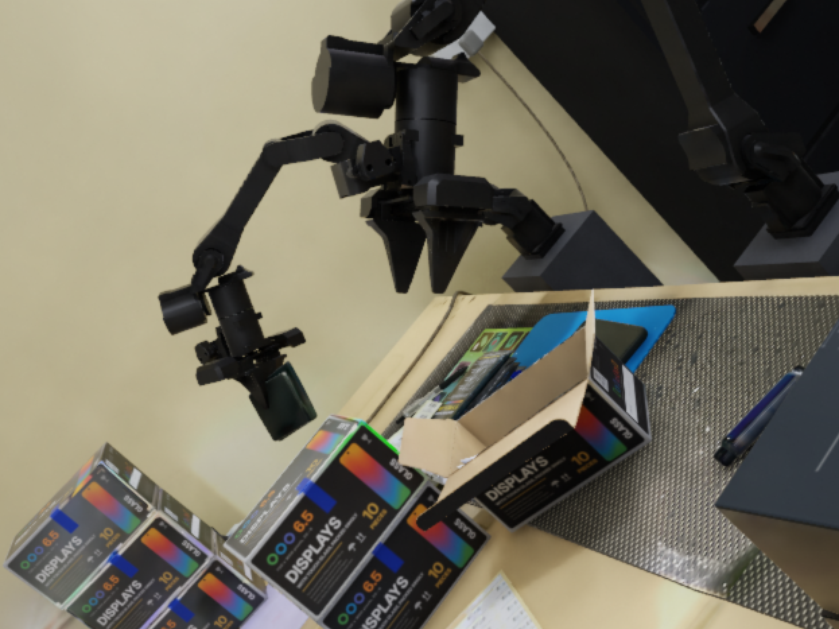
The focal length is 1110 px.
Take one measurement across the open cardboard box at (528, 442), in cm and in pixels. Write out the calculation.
Real size ≈ 14.2 cm
Opposite edges: (494, 392), (565, 498)
Size in pixels = √((565 - 494)² + (498 - 392)²) = 128 px
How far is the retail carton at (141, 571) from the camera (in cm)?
152.6
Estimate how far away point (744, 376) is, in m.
1.062
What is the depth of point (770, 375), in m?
1.030
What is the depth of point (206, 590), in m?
1.522
